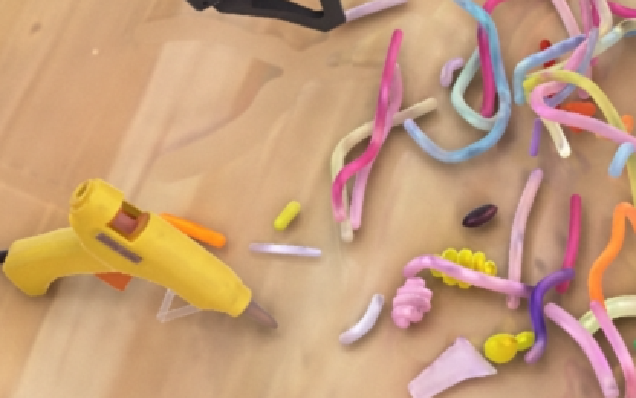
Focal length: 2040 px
**Can you estimate how far the point at column 613, row 339 is from the curved blue pipe cleaner located at column 497, row 61? Answer in a sentence.**
The estimated distance from the point at column 613, row 339 to the curved blue pipe cleaner located at column 497, row 61 is 20.7 centimeters.

**Depth estimate for the curved blue pipe cleaner located at column 497, row 61, please. Answer in a sentence.**
The range from the camera to the curved blue pipe cleaner located at column 497, row 61 is 118.9 centimeters.

**How far back from the lens is the hot pink pipe cleaner located at column 384, row 106? Answer in a sentence.**
The scene depth at the hot pink pipe cleaner located at column 384, row 106 is 117.1 centimeters.

